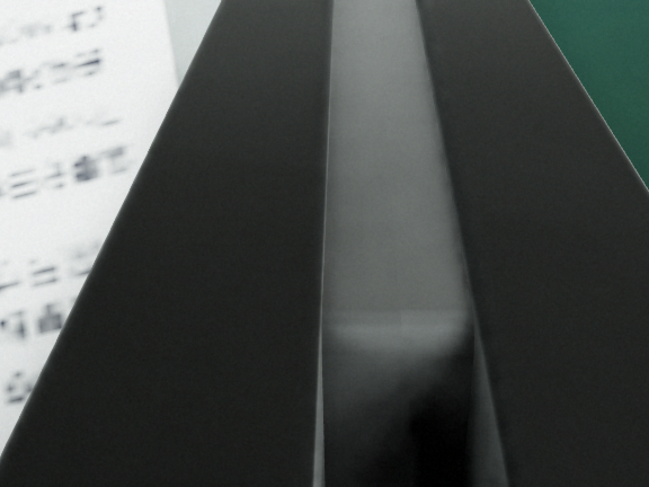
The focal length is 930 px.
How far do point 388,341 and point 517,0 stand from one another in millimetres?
32

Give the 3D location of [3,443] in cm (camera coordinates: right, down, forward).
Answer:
(-2.3, 1.4, 6.7)

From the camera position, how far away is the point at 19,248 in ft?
0.23

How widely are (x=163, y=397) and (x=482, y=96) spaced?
0.078ft

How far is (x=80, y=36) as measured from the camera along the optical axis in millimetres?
74

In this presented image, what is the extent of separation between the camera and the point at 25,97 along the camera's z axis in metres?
0.07

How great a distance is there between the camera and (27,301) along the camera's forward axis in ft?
0.23

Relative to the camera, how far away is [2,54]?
75 mm

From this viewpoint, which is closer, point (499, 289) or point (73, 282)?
point (499, 289)

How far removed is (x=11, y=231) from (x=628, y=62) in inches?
2.97

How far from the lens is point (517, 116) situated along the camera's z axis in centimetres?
4.2

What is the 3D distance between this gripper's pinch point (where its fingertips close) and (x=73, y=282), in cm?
2.3

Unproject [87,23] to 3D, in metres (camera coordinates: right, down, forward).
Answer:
(-0.019, -0.017, 0.074)

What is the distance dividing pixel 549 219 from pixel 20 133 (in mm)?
50

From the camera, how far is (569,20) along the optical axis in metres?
0.11

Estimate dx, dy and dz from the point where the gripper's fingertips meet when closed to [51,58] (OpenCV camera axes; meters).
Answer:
(-0.025, -0.009, 0.006)

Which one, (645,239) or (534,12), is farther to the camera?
(534,12)

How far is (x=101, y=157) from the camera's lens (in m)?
0.07

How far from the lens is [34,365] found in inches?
2.68

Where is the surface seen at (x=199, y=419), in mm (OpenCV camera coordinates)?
(-3, 5, 26)

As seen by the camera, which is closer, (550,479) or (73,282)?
(550,479)
